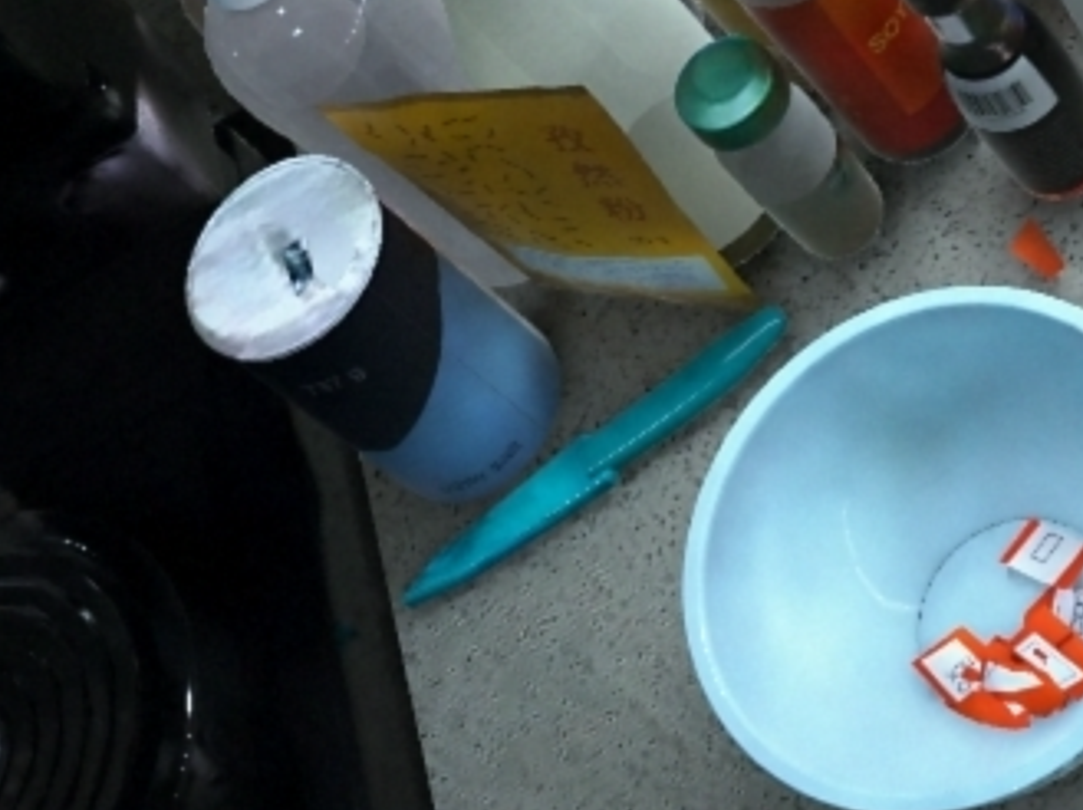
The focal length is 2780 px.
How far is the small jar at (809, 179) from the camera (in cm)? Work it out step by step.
Physical span ≈ 4.0 cm
Edge pixels: (770, 216), (848, 145)
Apparent span = √((848 - 770)² + (216 - 145)²) = 105 px
Distance from the camera = focal length × physical span / apparent span = 2780 × 4.0 / 105 = 105.9 cm
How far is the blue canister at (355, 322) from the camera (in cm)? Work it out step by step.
Physical span ≈ 16.2 cm
Edge pixels: (221, 204), (522, 468)
Apparent span = √((522 - 221)² + (468 - 204)²) = 400 px
Distance from the camera = focal length × physical span / apparent span = 2780 × 16.2 / 400 = 112.6 cm
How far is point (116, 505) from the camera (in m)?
1.137
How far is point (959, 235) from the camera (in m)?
1.084
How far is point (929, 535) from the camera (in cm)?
100.9
